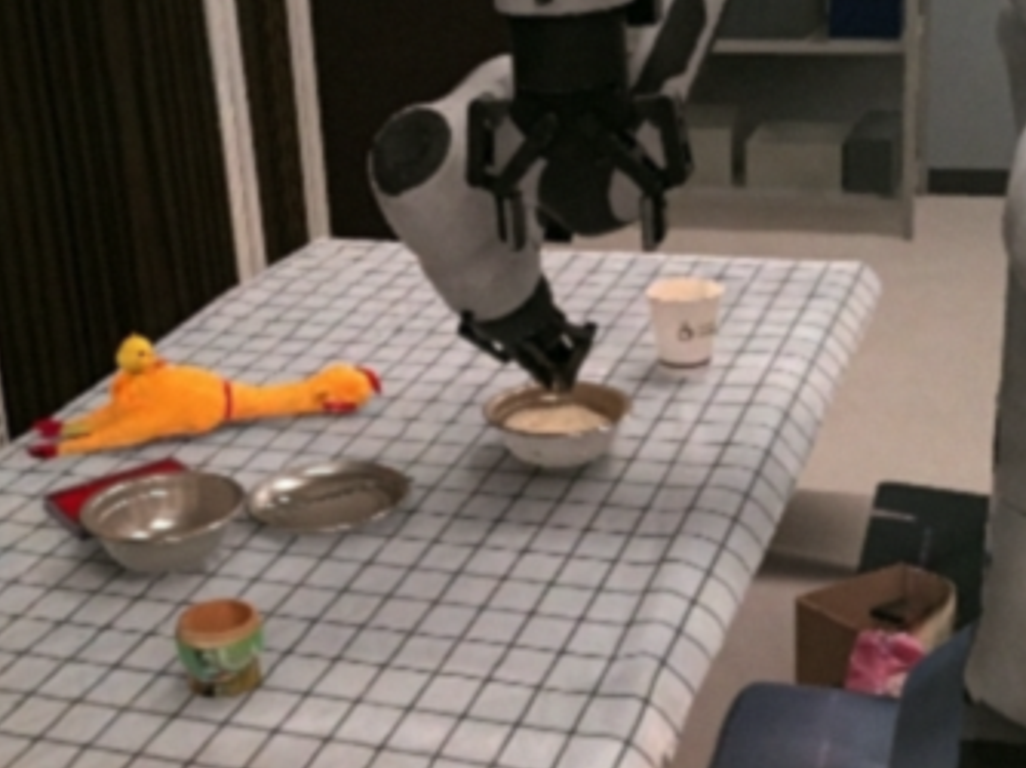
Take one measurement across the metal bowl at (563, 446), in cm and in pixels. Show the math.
Physical size ~ 11.2 cm
Opposite edges: (491, 423), (619, 423)
Apparent size = 619 - 491 = 128 px
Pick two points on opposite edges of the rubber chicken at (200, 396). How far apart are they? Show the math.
Physical size ~ 5.8 cm
Opposite edges: (196, 369), (206, 429)
Apparent size = sqrt((206 - 196)**2 + (429 - 369)**2) = 61 px
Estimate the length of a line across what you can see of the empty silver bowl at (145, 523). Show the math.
Physical size ~ 12.3 cm
Opposite edges: (77, 520), (230, 520)
Apparent size = 230 - 77 = 153 px
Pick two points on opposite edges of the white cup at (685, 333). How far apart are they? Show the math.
Physical size ~ 10.6 cm
Opposite edges: (685, 276), (685, 377)
Apparent size = 377 - 276 = 101 px
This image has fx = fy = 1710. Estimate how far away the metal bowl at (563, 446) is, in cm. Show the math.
Distance = focal length * physical size / apparent size = 1710 * 11.2 / 128 = 149.6 cm
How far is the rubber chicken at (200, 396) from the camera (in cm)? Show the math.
Distance = focal length * physical size / apparent size = 1710 * 5.8 / 61 = 162.6 cm
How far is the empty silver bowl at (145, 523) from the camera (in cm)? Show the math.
Distance = focal length * physical size / apparent size = 1710 * 12.3 / 153 = 137.5 cm
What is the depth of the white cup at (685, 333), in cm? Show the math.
Distance = focal length * physical size / apparent size = 1710 * 10.6 / 101 = 179.5 cm
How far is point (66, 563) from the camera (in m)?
1.383
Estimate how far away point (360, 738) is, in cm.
111.9
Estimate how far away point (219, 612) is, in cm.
120.8
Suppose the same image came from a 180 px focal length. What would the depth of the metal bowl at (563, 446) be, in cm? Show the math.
Distance = focal length * physical size / apparent size = 180 * 11.2 / 128 = 15.7 cm
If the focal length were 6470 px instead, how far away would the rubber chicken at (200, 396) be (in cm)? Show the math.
Distance = focal length * physical size / apparent size = 6470 * 5.8 / 61 = 615.2 cm
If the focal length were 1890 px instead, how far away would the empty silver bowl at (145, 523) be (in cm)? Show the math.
Distance = focal length * physical size / apparent size = 1890 * 12.3 / 153 = 151.9 cm
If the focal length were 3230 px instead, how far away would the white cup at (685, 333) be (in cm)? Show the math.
Distance = focal length * physical size / apparent size = 3230 * 10.6 / 101 = 339.0 cm
